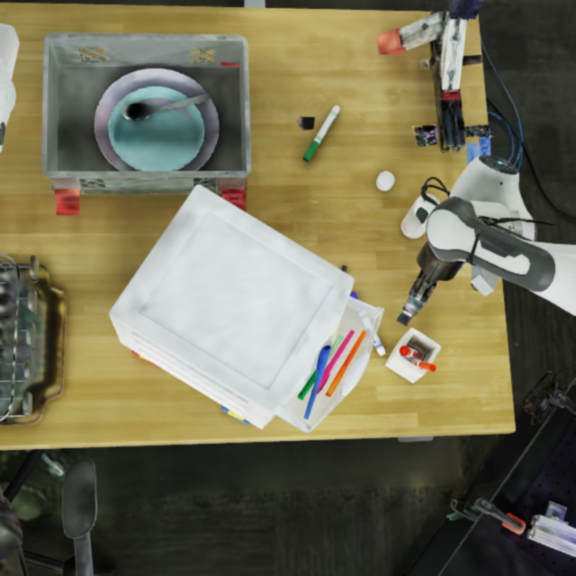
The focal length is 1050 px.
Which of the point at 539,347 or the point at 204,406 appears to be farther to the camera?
the point at 539,347

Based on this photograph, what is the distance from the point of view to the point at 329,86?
7.175 feet

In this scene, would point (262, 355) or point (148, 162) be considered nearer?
point (262, 355)

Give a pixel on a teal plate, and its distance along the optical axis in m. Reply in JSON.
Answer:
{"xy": [168, 127], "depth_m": 2.124}

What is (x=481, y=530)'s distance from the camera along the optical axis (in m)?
1.981

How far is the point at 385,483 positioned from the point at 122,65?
129.2 cm

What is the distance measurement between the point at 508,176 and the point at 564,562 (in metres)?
0.775

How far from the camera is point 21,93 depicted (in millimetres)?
2121

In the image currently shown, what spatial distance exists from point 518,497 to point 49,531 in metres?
1.248

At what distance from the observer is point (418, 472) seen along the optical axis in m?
2.772

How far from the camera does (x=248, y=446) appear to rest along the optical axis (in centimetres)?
274.7

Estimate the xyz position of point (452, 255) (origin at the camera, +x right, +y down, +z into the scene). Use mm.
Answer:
(251, -50, 1603)

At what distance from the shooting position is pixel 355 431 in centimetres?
202.1

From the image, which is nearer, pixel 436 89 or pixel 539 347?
pixel 436 89

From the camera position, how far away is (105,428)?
1.978 m

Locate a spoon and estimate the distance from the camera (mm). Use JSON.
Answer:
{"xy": [139, 111], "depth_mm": 2123}

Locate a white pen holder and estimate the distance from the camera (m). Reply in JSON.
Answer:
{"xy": [422, 343], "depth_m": 2.001}

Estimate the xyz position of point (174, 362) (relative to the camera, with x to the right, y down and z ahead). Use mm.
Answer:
(-196, 128, 1799)

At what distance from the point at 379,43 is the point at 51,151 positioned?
72.4 centimetres

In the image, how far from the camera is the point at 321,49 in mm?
2206
